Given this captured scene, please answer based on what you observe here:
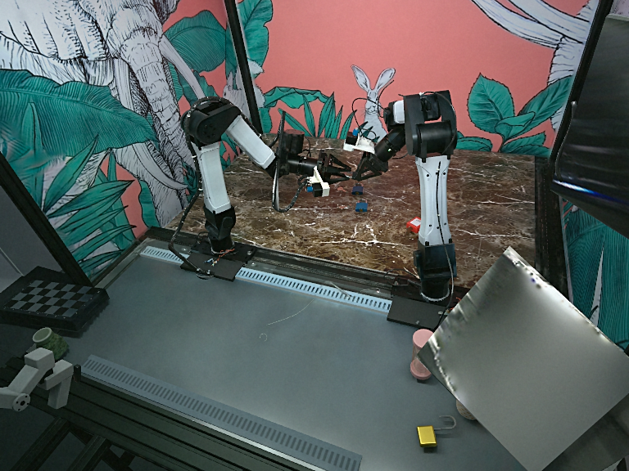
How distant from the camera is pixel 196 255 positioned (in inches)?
46.00

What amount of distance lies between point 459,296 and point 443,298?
0.145ft

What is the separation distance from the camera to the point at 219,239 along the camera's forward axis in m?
1.094

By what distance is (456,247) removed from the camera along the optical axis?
108.2 cm

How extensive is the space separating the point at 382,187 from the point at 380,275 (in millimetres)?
414

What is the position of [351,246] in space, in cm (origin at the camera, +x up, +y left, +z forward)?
(-3.2, -10.7, 113.1)

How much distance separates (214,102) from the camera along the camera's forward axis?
3.175 ft

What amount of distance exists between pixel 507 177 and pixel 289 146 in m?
0.738

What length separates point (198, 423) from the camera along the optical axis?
78.3 centimetres

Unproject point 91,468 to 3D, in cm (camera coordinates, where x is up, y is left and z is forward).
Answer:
(-45.1, 43.0, 75.8)

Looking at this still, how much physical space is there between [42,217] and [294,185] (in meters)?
0.760

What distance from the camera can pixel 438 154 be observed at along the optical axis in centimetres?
82.1

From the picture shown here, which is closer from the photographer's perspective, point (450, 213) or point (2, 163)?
point (2, 163)

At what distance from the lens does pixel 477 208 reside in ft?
3.934

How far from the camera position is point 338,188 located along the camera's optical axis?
1364mm

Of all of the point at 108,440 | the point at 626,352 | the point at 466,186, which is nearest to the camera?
the point at 626,352

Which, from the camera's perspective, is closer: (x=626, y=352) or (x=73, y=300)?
(x=626, y=352)
